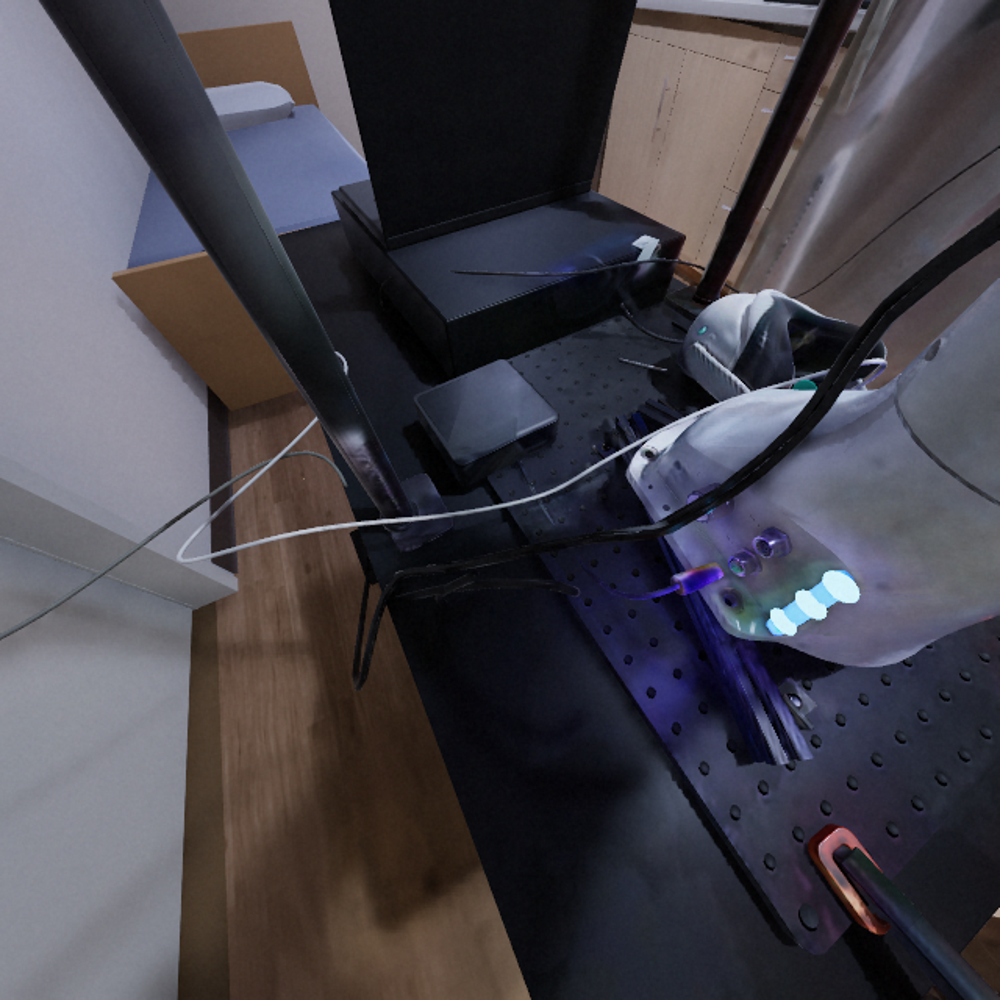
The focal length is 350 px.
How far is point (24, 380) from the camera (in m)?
0.71
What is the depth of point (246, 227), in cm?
13.8
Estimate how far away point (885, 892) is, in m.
0.19
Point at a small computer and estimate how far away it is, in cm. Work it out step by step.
Location: (455, 416)
Endpoints: (434, 444), (538, 392)
Size in pixels = sqrt((538 - 434)^2 + (444 - 392)^2) = 116 px
Physical size ≈ 12.2 cm
Depth = focal length * physical size / size in pixels = 350 * 12.2 / 116 = 36.8 cm
